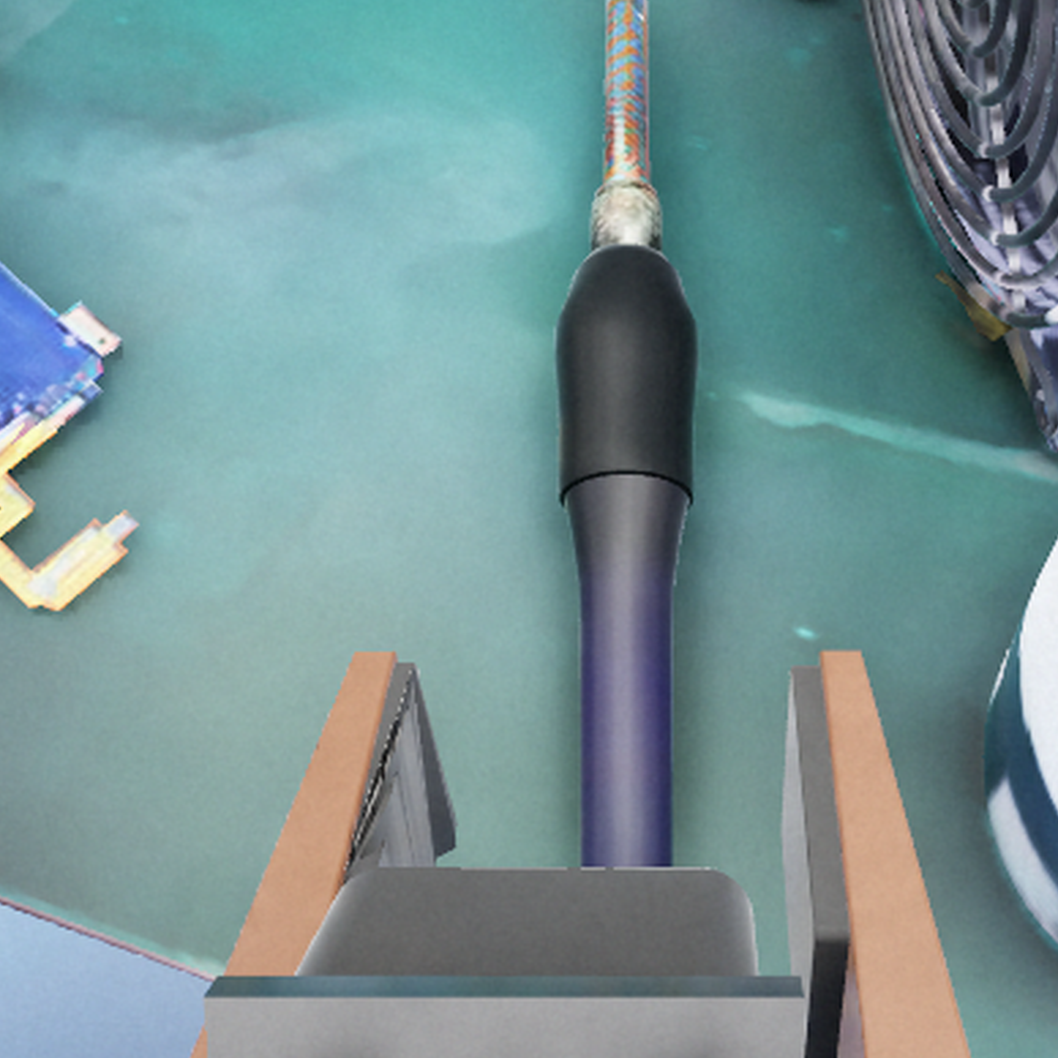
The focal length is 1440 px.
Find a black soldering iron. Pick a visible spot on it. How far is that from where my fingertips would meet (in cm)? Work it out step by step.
Where the fingertips would meet: at (611, 748), depth ~ 15.7 cm
Black soldering iron: at (647, 369), depth ~ 22.6 cm
Forward = object depth - fingertip depth = 22.6 - 15.7 = 6.9 cm
Right of the fingertips ~ 0.2 cm
Down from the fingertips ~ -5.3 cm
Total distance = sqrt(forward**2 + right**2 + down**2) = sqrt(6.9**2 + 0.2**2 + (-5.3)**2) = 8.7 cm
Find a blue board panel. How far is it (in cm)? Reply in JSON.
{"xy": [23, 402], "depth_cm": 24.6}
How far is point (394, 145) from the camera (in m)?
0.273
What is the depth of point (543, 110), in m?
0.276
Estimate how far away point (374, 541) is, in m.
0.239
